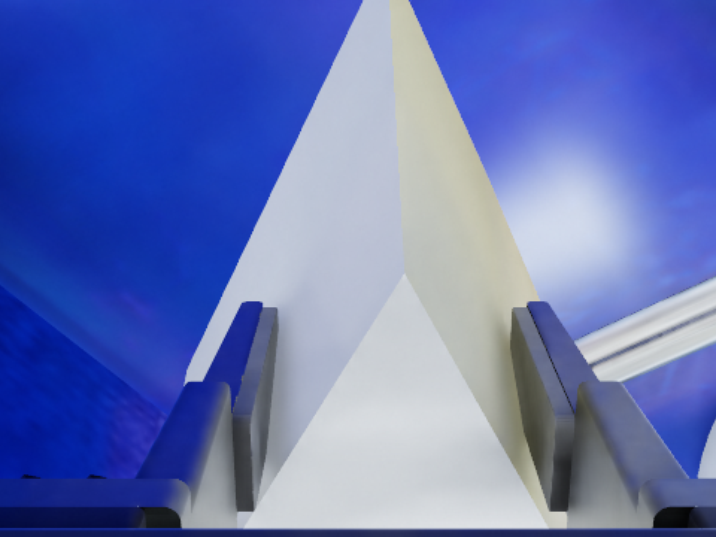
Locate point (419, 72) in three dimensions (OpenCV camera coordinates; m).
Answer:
(0.013, -0.042, 0.203)

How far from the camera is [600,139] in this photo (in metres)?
0.415

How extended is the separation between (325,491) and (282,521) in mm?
12

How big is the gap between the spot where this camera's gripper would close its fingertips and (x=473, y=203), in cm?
3.9

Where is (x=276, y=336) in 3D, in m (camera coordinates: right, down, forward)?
(-0.016, 0.014, 0.192)

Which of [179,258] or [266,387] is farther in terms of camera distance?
[179,258]

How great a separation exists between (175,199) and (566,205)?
179 mm

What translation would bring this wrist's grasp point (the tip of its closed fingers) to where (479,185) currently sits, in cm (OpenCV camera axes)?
(2.2, -3.6, 3.6)

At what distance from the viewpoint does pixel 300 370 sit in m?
0.169

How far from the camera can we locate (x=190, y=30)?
0.385 metres

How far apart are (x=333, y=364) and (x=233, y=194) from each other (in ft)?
0.972

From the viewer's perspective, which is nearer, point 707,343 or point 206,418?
point 206,418

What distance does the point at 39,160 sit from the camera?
427 millimetres

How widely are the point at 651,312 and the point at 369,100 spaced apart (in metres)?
0.334

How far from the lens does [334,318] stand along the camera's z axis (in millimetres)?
158

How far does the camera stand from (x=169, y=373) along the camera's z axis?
51.6cm

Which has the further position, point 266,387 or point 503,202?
point 503,202

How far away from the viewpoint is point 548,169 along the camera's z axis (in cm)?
42.6

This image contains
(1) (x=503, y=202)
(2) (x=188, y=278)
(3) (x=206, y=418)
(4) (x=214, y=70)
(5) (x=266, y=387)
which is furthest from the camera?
(2) (x=188, y=278)

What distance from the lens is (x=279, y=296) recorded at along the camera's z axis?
0.206 metres

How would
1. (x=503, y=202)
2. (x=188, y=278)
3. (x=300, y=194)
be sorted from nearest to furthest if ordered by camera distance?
(x=300, y=194) < (x=503, y=202) < (x=188, y=278)

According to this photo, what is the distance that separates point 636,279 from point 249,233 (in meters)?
0.189

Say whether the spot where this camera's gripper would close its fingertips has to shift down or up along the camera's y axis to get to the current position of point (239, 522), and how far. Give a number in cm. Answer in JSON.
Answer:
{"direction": "down", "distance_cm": 3.1}

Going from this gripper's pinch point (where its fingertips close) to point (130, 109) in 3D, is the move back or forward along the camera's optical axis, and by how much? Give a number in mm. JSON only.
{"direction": "forward", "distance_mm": 211}

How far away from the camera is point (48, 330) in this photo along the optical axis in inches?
19.30

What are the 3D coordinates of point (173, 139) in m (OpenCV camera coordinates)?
(-0.080, -0.056, 0.419)

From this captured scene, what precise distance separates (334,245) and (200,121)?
0.833 ft
